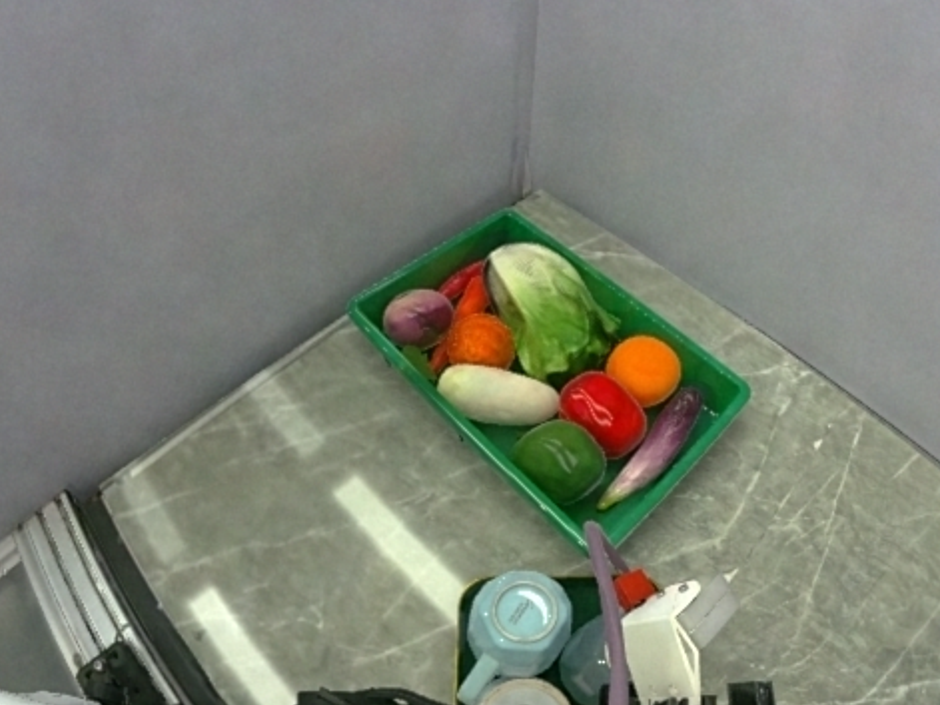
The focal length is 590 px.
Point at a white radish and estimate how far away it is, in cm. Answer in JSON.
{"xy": [533, 402], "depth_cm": 57.9}
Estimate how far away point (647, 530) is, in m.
0.530
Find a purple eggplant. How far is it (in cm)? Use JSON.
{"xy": [673, 438], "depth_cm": 55.7}
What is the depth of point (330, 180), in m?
0.604
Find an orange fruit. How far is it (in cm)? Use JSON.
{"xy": [645, 360], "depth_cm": 58.0}
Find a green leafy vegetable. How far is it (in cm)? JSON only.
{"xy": [559, 316], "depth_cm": 61.8}
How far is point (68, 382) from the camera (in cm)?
48.1
